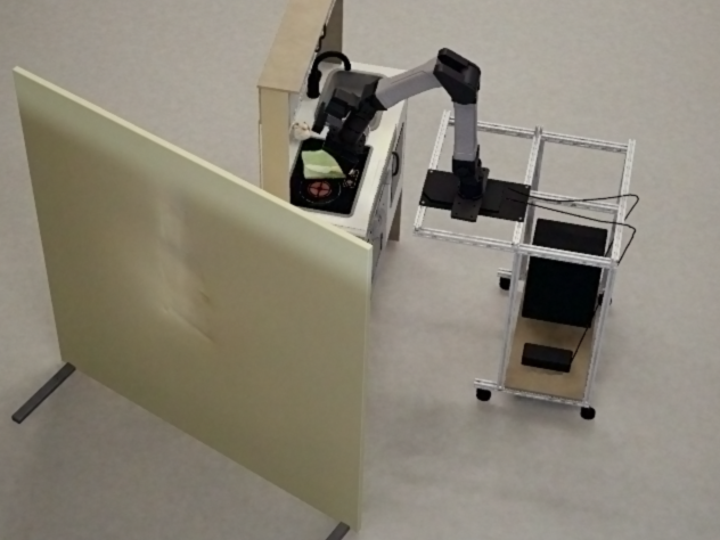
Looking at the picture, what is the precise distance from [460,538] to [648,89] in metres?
1.974

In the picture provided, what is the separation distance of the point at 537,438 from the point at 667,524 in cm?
43.8

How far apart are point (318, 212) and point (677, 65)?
200.1cm

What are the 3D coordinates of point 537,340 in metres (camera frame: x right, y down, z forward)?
(0.513, 0.203, 4.833)

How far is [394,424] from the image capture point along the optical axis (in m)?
4.723

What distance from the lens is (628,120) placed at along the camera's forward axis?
5618mm

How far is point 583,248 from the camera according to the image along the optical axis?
4.722 m

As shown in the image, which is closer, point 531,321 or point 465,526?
point 465,526

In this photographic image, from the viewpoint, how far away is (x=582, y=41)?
19.335ft

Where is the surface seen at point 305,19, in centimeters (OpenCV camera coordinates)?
(-13.6, -62.7, 418.5)

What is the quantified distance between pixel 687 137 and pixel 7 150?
2248 mm

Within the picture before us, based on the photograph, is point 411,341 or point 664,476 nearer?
point 664,476

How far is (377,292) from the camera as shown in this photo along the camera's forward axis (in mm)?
5063

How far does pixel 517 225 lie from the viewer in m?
4.332

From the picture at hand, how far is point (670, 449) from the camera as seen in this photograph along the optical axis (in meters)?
4.686

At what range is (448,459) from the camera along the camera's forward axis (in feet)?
15.236

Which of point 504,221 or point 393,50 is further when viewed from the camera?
point 393,50

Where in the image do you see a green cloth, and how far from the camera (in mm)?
(319, 158), 4452 mm
